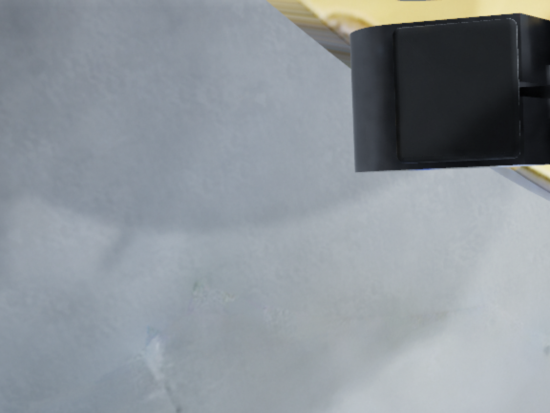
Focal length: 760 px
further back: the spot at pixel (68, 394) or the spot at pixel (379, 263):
the spot at pixel (379, 263)
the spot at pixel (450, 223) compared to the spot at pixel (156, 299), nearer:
the spot at pixel (156, 299)
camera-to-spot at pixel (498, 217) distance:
1.35 m
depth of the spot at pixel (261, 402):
1.21 m
